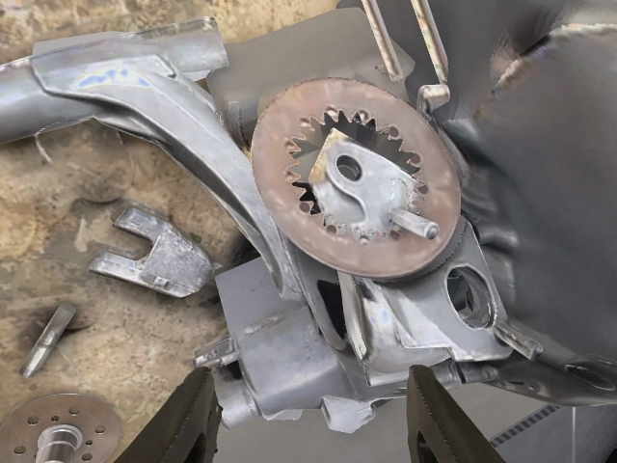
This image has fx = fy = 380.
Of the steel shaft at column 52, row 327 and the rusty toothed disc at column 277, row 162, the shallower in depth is the rusty toothed disc.
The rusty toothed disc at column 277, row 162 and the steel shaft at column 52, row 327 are 283 mm apart.
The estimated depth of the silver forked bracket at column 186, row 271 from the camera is 361 mm.
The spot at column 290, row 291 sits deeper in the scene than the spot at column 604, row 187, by 167 mm.
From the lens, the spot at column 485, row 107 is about 167 mm away.
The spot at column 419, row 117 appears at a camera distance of 190 mm.
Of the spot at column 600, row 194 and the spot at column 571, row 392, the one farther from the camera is the spot at column 571, row 392.
